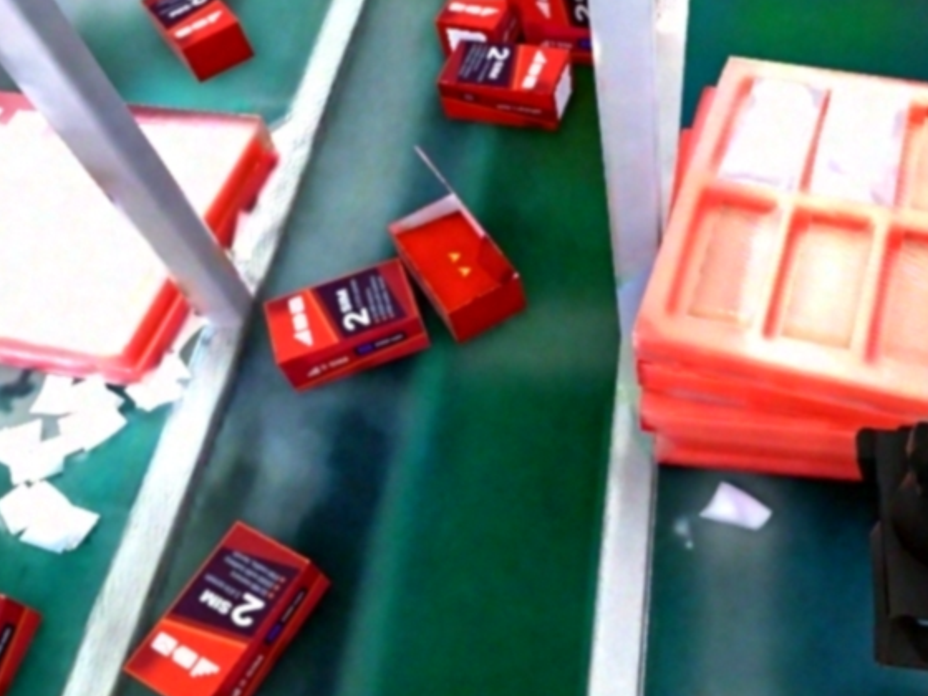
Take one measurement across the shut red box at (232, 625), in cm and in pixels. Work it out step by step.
Physical span ~ 9.5 cm
Opposite edges: (183, 591), (277, 657)
Span in pixels = sqrt((277 - 183)**2 + (657 - 591)**2) = 115 px
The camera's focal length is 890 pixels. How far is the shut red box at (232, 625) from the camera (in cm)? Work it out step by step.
Distance = focal length * physical span / span in pixels = 890 * 9.5 / 115 = 73.5 cm
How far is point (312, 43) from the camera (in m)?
1.188
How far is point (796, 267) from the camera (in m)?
0.704
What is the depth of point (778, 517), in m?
0.778
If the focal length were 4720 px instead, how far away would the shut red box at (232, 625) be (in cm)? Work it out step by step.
Distance = focal length * physical span / span in pixels = 4720 * 9.5 / 115 = 389.9 cm
